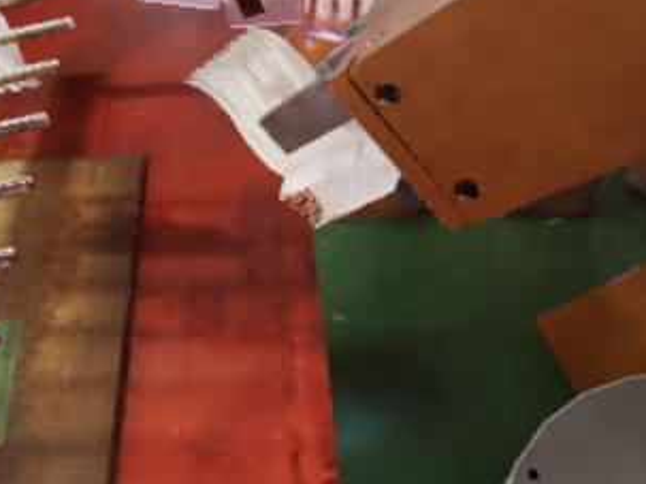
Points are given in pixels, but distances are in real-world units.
- distance pixel x=542, y=88 to pixel x=593, y=154: 16 mm.
- pixel x=5, y=376 camera depth: 369 mm.
- estimated depth of pixel x=103, y=421: 356 mm.
- closer to camera (pixel x=39, y=393 vs pixel x=542, y=88): Pixel x=542, y=88.
